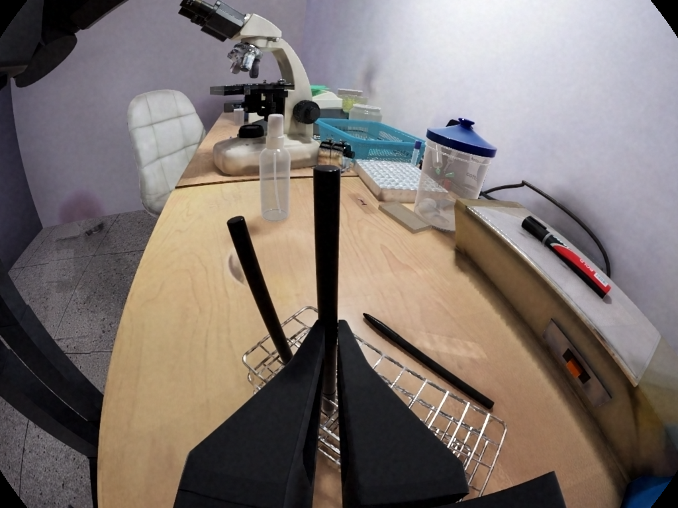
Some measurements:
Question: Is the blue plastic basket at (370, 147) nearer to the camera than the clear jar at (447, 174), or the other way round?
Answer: That's the clear jar.

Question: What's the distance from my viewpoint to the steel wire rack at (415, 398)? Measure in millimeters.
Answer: 137 mm.

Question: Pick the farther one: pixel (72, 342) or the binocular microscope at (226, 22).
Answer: Pixel (72, 342), by depth.

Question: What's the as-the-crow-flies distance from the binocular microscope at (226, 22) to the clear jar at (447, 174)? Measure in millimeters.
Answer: It's about 464 mm.

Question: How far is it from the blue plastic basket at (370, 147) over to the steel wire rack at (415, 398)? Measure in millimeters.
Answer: Best guess: 541 mm.

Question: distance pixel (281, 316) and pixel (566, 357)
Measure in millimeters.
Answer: ~281 mm

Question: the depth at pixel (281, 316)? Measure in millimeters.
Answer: The camera is 248 mm from pixel (281, 316).

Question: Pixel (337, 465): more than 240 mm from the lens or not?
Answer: No

